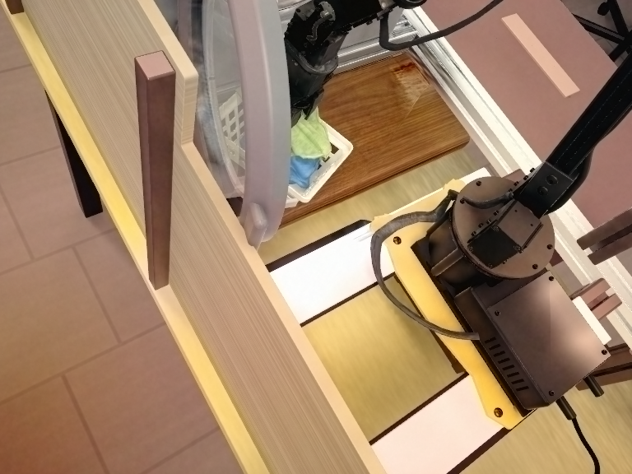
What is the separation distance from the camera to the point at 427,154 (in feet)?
2.372

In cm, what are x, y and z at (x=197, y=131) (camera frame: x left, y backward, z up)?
(11.4, -50.7, 10.2)

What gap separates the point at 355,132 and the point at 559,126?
1.709 ft

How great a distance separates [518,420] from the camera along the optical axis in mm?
486

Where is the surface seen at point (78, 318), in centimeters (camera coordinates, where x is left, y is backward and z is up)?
(60.7, -134.0, -20.7)

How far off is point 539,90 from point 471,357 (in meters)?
0.734

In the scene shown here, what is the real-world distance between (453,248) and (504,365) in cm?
11.6

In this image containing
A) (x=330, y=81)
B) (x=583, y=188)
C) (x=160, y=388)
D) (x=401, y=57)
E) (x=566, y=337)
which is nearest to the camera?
(x=566, y=337)

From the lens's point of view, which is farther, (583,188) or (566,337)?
(583,188)

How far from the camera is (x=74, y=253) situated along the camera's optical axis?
1.403 meters

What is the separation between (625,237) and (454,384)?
301 mm

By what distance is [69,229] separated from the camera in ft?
4.682

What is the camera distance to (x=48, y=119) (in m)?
1.543

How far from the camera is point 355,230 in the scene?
535mm

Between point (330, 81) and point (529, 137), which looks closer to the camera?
point (330, 81)

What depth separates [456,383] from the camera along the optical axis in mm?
495

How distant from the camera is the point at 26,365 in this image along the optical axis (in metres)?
1.265

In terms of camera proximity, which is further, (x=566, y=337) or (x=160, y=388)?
(x=160, y=388)

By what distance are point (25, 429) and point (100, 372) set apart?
0.197 meters

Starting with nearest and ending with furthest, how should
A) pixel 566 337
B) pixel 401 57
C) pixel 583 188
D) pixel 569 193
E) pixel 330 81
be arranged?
pixel 569 193 → pixel 566 337 → pixel 330 81 → pixel 401 57 → pixel 583 188

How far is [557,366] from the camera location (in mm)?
461

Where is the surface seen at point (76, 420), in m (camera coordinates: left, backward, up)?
(0.570, -1.245, -0.435)

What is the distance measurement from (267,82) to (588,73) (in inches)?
40.64
